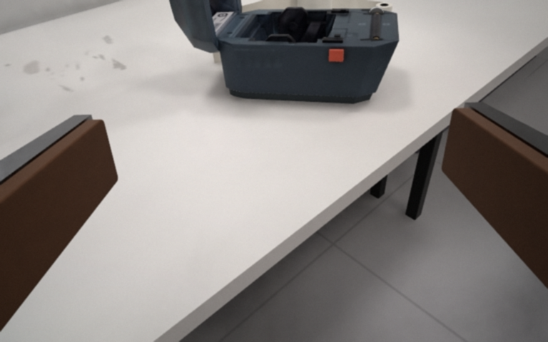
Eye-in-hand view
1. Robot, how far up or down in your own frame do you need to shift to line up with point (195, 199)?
175 mm down.
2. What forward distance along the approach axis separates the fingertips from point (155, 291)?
159 mm.
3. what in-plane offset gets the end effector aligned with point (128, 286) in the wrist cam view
125 mm to the left / 202 mm down.
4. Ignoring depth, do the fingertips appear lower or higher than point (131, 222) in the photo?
Higher.
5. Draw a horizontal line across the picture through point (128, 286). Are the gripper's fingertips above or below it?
Above.
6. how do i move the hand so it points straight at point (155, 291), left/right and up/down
101 mm to the left / 201 mm down.
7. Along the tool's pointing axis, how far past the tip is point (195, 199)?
264 mm.
